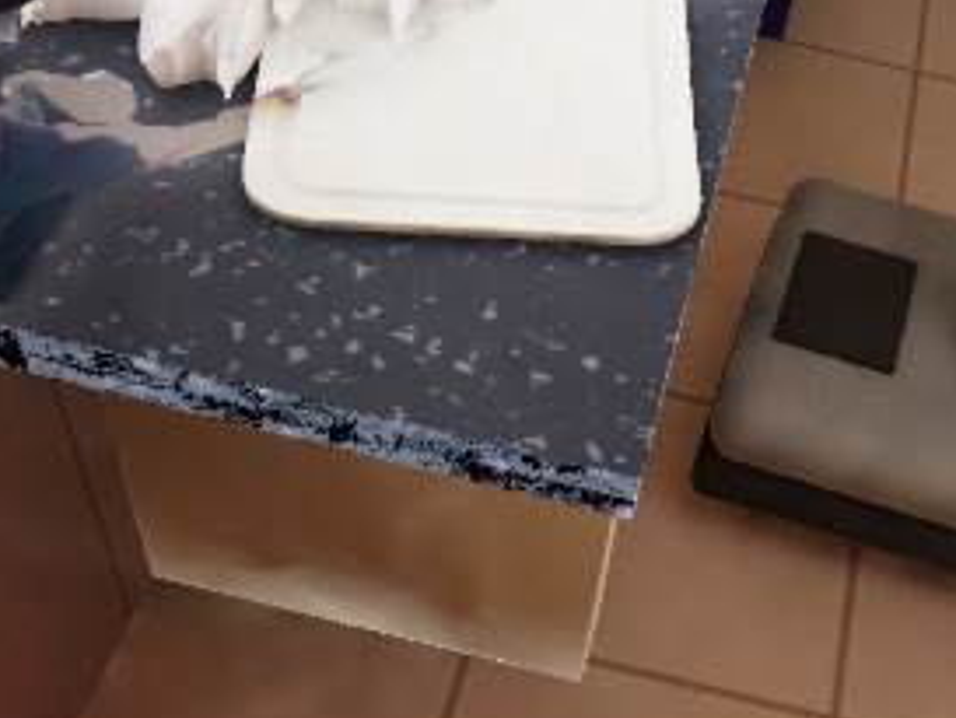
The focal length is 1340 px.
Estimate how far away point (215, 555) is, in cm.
144.0
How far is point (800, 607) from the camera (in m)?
1.59
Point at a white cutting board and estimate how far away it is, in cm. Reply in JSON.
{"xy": [590, 36], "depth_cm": 70.1}
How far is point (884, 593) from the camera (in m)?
1.62
